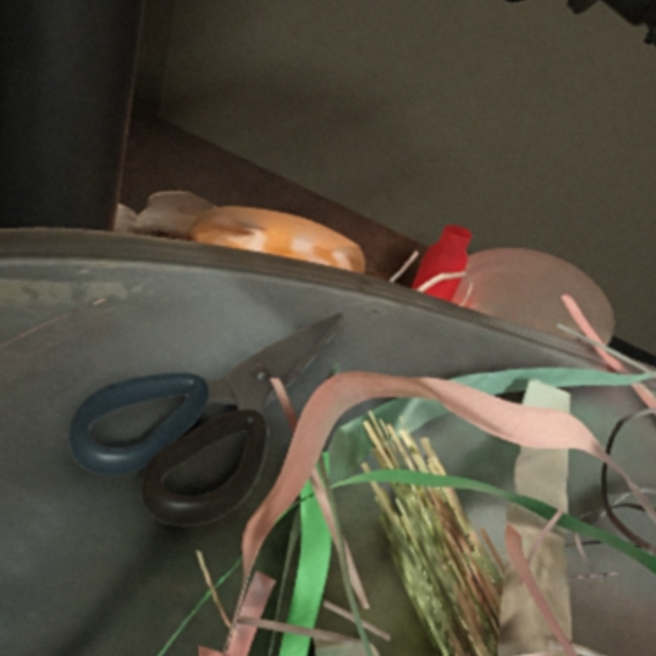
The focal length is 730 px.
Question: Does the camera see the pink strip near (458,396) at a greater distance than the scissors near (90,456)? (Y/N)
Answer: N

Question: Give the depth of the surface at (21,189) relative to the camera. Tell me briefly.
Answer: About 64.4cm from the camera.

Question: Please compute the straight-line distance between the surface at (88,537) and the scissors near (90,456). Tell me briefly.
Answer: Best guess: 3.4cm.

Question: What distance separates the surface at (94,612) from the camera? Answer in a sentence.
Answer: The depth is 25.4cm.

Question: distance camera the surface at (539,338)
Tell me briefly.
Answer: 52.2cm, roughly.

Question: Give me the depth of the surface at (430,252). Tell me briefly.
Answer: Maybe 183.6cm.

